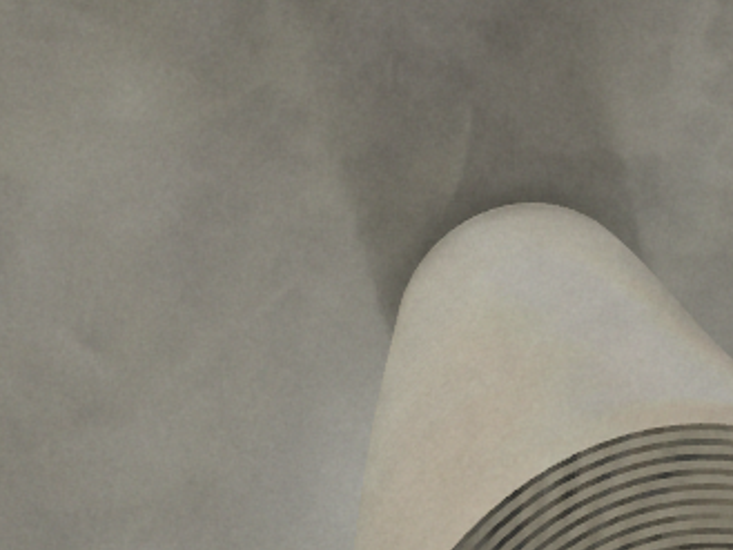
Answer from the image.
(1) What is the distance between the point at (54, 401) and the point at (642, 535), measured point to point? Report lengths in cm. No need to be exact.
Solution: 31 centimetres
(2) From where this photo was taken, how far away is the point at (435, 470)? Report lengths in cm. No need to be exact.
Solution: 14 centimetres
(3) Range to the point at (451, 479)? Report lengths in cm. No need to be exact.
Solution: 13 centimetres
